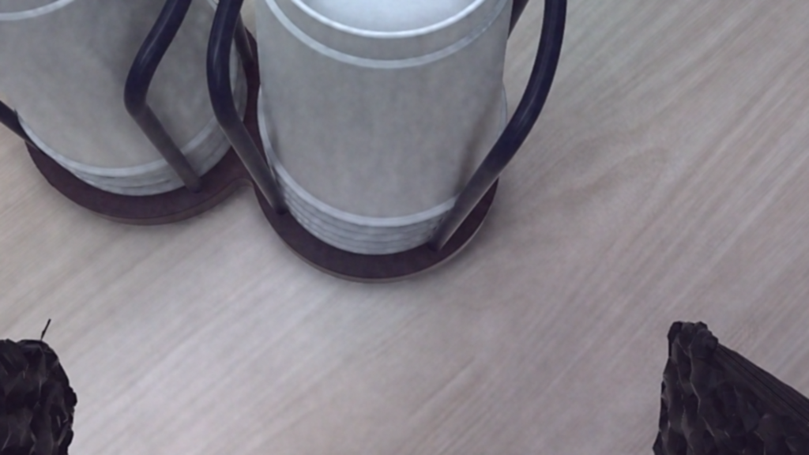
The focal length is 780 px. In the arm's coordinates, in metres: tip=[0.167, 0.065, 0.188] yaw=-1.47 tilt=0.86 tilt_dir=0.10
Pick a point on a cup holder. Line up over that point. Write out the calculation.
Cup holder: at (195, 198)
Going straight down, the gripper lands at: (371, 403)
Gap right in the image ~ -0.073 m
Gap up in the image ~ 0.086 m
Image right, in the arm's axes = (cos(yaw), sin(yaw)) = (cos(-1.47), sin(-1.47)) = (0.101, -0.995)
Image up, in the arm's axes = (-sin(yaw), cos(yaw)) = (0.995, 0.101)
Move = gap right * image right + gap up * image up = -0.073 * (0.101, -0.995) + 0.086 * (0.995, 0.101) = (0.078, 0.081) m
Goal = tip + move = (0.167, 0.065) + (0.078, 0.081) = (0.245, 0.146) m
Distance to move = sqrt(0.078**2 + 0.081**2) = 0.112 m
Lined up to begin with (within 0.02 m)? 0.112 >= 0.02, so no
